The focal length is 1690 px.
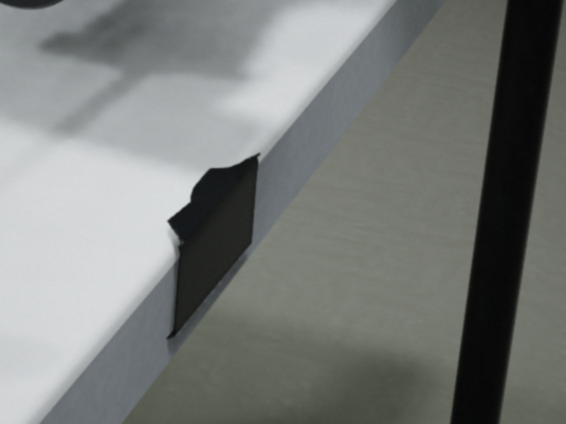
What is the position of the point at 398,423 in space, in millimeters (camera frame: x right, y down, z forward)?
(109, 201, 1606)

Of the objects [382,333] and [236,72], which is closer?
[236,72]

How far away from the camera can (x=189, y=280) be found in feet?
1.18

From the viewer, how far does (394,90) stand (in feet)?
7.57

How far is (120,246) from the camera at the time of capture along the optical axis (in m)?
0.35

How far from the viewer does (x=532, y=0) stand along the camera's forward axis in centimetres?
91.2

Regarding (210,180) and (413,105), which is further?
(413,105)

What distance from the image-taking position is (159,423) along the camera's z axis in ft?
5.18

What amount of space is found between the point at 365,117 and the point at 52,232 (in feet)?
6.16

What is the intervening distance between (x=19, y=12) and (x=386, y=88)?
73.37 inches

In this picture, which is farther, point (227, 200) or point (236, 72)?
point (236, 72)

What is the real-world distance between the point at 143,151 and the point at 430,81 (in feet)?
6.46

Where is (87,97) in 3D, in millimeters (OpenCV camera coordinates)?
(-48, -28, 417)

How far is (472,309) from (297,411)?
24.64 inches

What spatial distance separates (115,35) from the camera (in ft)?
1.49

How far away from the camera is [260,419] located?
1597 millimetres

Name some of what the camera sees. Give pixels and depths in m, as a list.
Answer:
- tape [214, 235]: 0.370 m

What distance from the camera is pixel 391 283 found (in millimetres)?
1840
